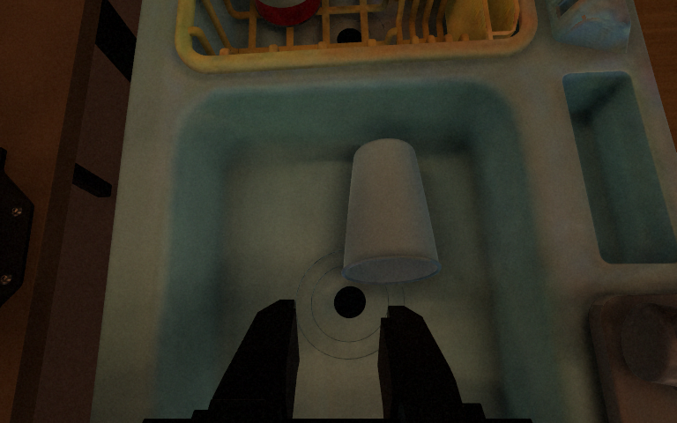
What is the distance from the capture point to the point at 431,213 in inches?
9.72

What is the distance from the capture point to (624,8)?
0.632 feet

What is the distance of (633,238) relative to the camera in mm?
204

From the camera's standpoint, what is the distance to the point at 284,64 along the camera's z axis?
0.208 m

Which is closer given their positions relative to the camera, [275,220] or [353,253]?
[353,253]

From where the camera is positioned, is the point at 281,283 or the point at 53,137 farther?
the point at 53,137

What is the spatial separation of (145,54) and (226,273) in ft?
0.415

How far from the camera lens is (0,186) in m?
0.312

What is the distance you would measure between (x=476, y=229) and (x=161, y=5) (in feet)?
0.713

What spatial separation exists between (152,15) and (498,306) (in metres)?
0.244

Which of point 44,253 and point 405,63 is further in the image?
point 44,253

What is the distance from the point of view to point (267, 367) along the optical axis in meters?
0.111

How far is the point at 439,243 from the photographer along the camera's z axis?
24.2 centimetres

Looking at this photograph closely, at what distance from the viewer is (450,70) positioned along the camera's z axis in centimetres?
20.7

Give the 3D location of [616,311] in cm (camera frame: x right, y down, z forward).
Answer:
(11.0, 4.0, 16.4)

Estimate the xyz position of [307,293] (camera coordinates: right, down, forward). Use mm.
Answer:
(-18, 47, 238)

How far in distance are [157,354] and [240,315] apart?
6.3 centimetres
